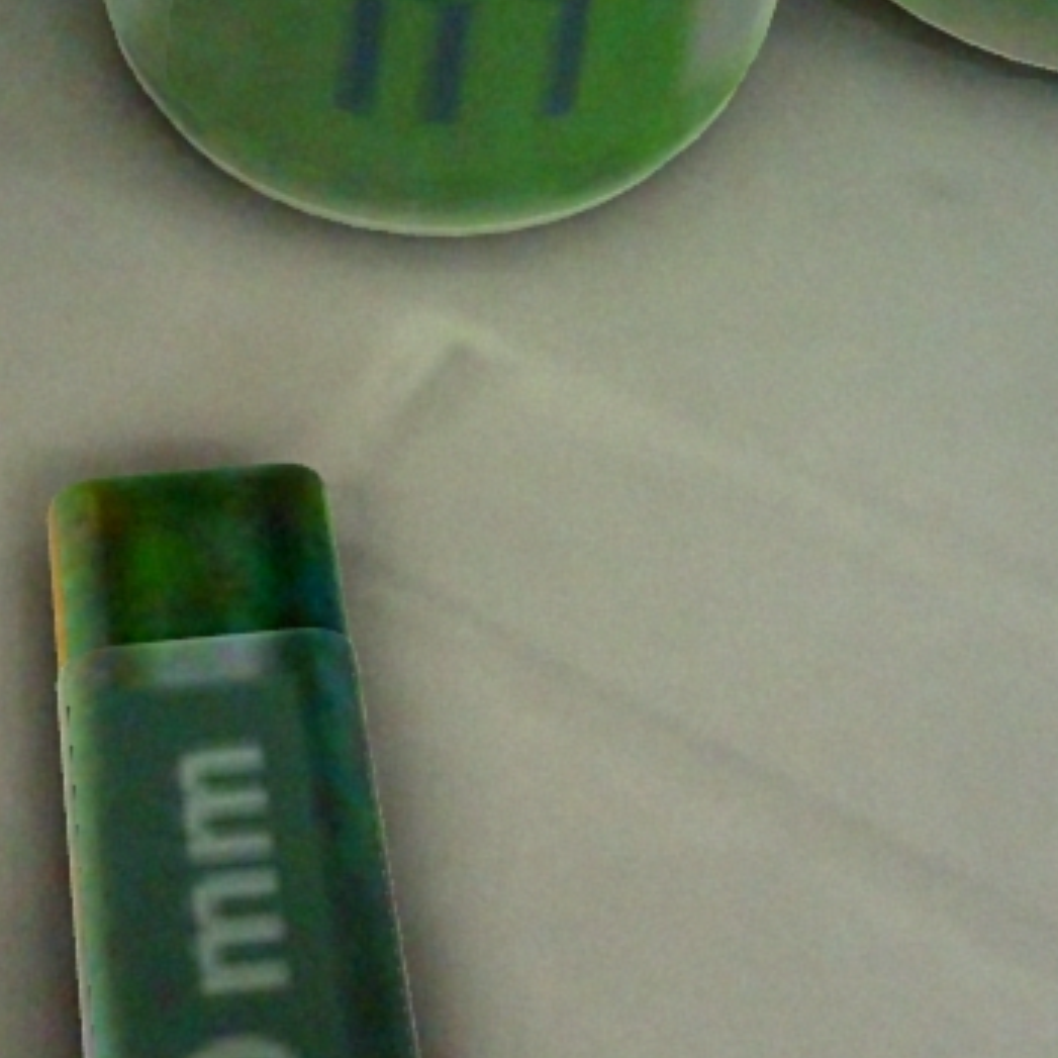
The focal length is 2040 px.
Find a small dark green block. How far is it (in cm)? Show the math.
Position in the image: (177, 610)
Endpoints: (78, 980), (402, 951)
Size in pixels = sqrt((402 - 78)^2 + (980 - 951)^2) = 325 px
Actual size ≈ 2.1 cm
Distance = focal length * actual size / size in pixels = 2040 * 2.1 / 325 = 13.2 cm
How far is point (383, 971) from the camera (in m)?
0.131
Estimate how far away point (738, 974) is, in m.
0.142
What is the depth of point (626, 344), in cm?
16.8
